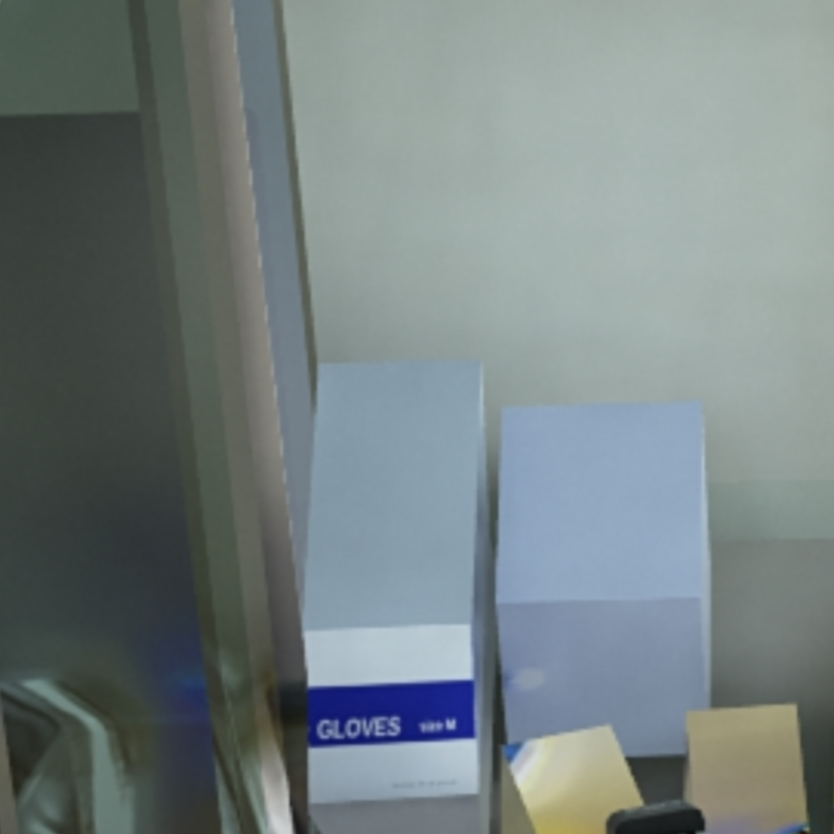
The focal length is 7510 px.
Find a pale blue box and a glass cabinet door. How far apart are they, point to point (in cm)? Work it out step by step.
Pale blue box: at (623, 573), depth ~ 362.6 cm
Glass cabinet door: at (96, 327), depth ~ 304.7 cm
Gap in the image plane ~ 21.2 cm
Depth gap = 362.6 - 304.7 = 57.9 cm
Straight-line distance = sqrt(gap in the image plane**2 + depth gap**2) = sqrt(21.2**2 + 57.9**2) = 61.7 cm
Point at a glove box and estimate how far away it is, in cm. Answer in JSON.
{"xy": [423, 721], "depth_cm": 358.4}
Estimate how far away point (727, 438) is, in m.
3.823
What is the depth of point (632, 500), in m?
3.667
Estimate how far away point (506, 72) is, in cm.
366.5
